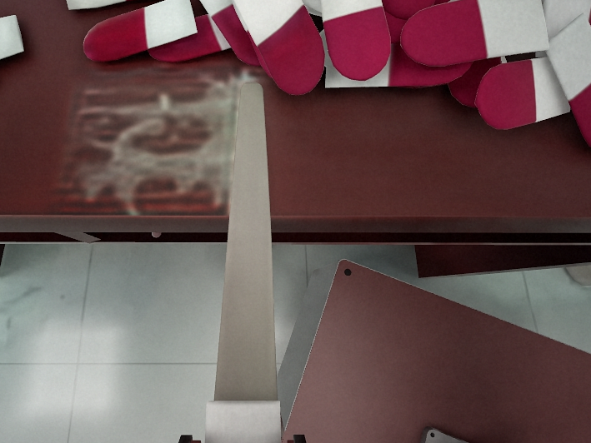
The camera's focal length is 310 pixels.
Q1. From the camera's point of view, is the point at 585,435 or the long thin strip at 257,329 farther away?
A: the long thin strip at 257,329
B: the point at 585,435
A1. B

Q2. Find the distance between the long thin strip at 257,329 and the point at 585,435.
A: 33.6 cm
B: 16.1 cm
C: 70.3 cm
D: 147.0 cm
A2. C

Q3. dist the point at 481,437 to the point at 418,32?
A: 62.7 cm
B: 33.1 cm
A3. A

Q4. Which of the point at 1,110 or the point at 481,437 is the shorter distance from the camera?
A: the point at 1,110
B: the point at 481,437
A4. A

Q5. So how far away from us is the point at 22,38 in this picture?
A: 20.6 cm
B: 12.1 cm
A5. B

